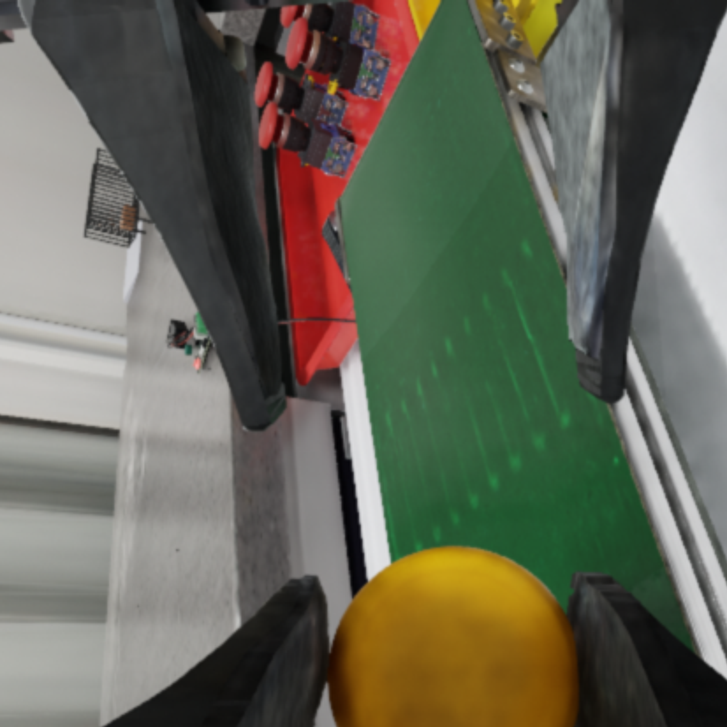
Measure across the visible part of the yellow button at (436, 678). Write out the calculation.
Real size ≈ 3.6 cm
Edge pixels: (327, 678), (579, 678)
Apparent size = 579 - 327 = 252 px
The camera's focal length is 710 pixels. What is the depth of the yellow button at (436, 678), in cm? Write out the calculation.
Depth = focal length * real size / apparent size = 710 * 3.6 / 252 = 10.1 cm
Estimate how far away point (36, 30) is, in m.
0.101
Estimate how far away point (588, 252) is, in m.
0.130
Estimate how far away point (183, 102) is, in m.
0.107
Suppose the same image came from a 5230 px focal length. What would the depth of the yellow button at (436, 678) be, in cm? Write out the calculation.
Depth = focal length * real size / apparent size = 5230 * 3.6 / 252 = 74.7 cm
